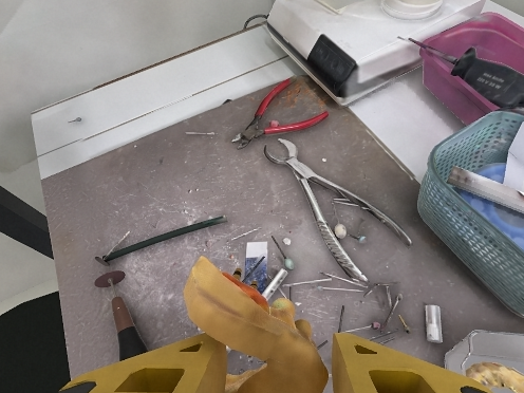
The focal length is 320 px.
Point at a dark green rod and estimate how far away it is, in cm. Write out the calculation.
Location: (143, 244)
Endpoints: (107, 256), (226, 217)
Size in pixels = √((226 - 107)² + (256 - 217)²) = 125 px
Physical size ≈ 12.9 cm
Depth = focal length · physical size / size in pixels = 320 · 12.9 / 125 = 33.0 cm
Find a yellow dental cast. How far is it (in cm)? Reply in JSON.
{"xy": [234, 311], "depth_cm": 7.3}
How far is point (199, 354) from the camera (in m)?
0.072
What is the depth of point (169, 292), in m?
0.312
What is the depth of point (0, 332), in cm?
52.9
